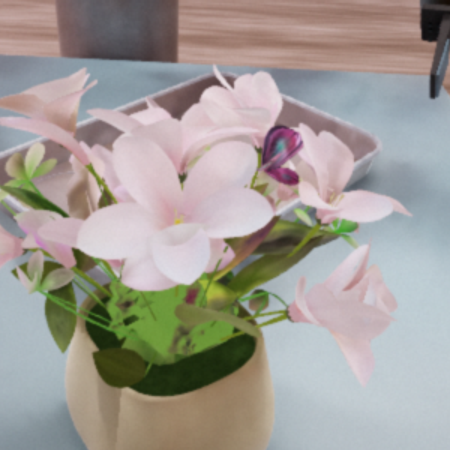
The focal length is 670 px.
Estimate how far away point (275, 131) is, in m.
0.31
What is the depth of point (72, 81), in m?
0.30
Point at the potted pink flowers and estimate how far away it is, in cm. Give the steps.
Position in the image: (144, 341)
Opposite edges: (57, 346), (311, 129)
Size in the image = √((311 − 57)² + (346 − 129)²) = 334 px
True size ≈ 15.4 cm
Distance from the camera = focal length × true size ÷ size in the image = 670 × 15.4 ÷ 334 = 30.9 cm
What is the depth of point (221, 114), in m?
0.31
